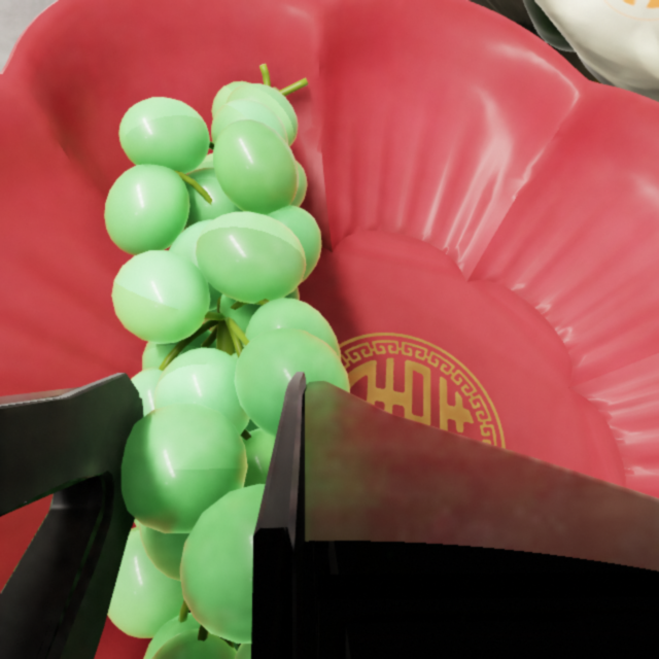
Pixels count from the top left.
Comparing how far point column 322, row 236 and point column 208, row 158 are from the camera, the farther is point column 322, row 236.
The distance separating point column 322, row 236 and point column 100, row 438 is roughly 12.2 cm.
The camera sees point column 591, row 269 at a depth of 18.3 cm.
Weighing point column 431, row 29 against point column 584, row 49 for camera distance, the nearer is point column 431, row 29.
